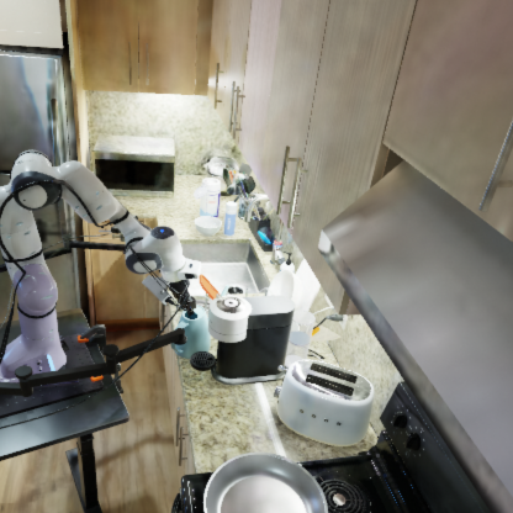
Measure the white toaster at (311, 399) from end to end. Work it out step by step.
Actual size: about 31.4 cm
Edges: (275, 390), (370, 414)
Size in pixels = sqrt((370 - 275)^2 + (414 - 390)^2) = 98 px
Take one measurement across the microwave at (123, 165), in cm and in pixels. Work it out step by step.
Actual size: about 46.2 cm
Edges: (92, 164), (174, 169)
Size in pixels = sqrt((174 - 92)^2 + (169 - 164)^2) = 82 px
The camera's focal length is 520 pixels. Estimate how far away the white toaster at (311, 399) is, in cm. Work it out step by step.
Distance from the camera = focal length * actual size / size in pixels = 520 * 31.4 / 98 = 166.6 cm
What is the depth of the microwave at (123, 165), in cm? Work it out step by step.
Distance from the camera = focal length * actual size / size in pixels = 520 * 46.2 / 82 = 293.0 cm
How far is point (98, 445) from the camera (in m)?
2.611
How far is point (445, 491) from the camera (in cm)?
119.6
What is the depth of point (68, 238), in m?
2.117
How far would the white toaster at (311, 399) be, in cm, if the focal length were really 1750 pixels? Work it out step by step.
Distance from the camera = focal length * actual size / size in pixels = 1750 * 31.4 / 98 = 560.7 cm
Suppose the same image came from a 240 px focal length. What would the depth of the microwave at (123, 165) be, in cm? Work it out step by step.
Distance from the camera = focal length * actual size / size in pixels = 240 * 46.2 / 82 = 135.2 cm
